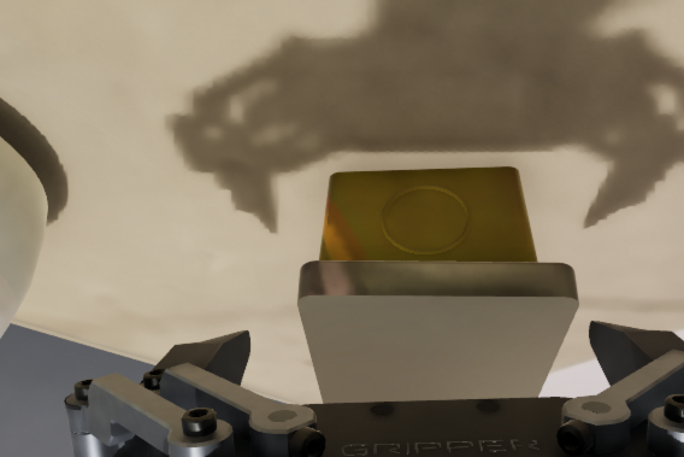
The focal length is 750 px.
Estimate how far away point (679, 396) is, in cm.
12.0
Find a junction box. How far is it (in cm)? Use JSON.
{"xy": [371, 317], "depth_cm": 19.9}
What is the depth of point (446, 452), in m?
0.12
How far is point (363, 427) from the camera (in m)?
0.13
